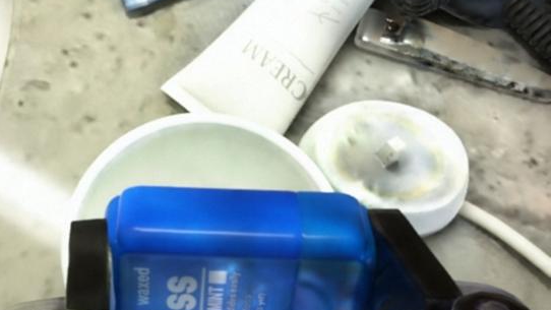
### how much further does the gripper need to advance to be level with the white tube seen at (239,76)
I need it in cm.
15.3 centimeters

### Give the fingertip-relative position of the flat metallic clip seen at (425,41), gripper frame. I need it in cm.
9.6 centimeters to the right, 0.3 centimeters up, 16.4 centimeters forward

### Question for the scene: gripper goes 7 centimeters ahead in its facing direction — is the point at (67,117) still beyond it? Write 1 for yes and 0 for no.
1

### how much do we shift the wrist sideways to center the fingers on the white tube seen at (239,76)
I need it in cm.
2.4 centimeters to the right

### By how much, and which way, is the point at (67,117) off to the side of the gripper in cm?
3.9 centimeters to the left

